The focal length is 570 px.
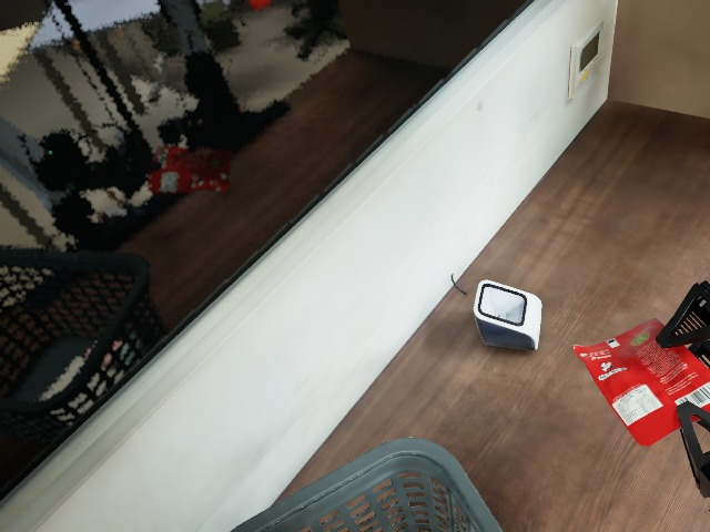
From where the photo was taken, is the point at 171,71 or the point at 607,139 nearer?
the point at 171,71

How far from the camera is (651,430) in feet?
1.98

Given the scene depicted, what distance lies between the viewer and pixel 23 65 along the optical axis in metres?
0.46

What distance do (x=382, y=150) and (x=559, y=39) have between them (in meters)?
0.52

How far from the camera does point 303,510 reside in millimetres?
623

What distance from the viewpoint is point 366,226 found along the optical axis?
0.84 metres

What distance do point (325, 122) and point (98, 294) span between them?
13.88 inches

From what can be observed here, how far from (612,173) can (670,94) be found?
0.876 feet

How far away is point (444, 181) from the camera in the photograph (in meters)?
0.96

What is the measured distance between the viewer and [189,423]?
2.300ft

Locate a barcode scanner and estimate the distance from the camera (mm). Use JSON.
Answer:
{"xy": [521, 314], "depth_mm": 986}

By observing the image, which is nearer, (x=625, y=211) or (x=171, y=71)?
(x=171, y=71)

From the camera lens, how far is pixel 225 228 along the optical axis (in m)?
0.68

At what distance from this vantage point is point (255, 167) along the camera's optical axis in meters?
0.68

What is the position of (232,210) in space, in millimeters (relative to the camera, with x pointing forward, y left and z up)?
(680, 146, 67)

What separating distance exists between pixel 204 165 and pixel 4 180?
0.20 meters

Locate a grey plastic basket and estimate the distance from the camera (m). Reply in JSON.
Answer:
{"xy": [382, 456], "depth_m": 0.637}

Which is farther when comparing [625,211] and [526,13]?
[625,211]

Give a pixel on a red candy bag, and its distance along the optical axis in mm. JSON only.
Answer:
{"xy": [638, 388], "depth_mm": 637}

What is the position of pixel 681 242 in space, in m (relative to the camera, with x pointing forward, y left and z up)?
(1.094, -0.626, 0.046)
